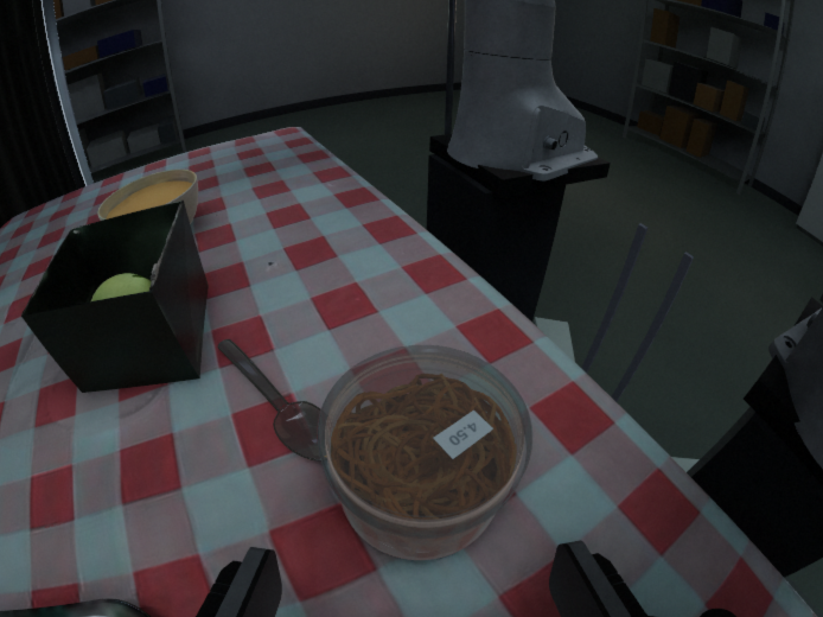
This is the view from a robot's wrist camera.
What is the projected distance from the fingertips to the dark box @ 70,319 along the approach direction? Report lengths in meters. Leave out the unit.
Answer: 0.084
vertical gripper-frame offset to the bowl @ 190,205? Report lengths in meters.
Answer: up: 0.149
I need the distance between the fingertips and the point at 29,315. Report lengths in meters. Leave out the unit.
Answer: 0.249
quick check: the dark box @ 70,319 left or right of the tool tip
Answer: left
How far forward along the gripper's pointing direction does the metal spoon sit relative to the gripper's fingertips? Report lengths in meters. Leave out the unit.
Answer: 0.111
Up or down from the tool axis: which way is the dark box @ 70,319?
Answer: up
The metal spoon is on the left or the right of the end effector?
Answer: left
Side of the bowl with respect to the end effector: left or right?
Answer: left
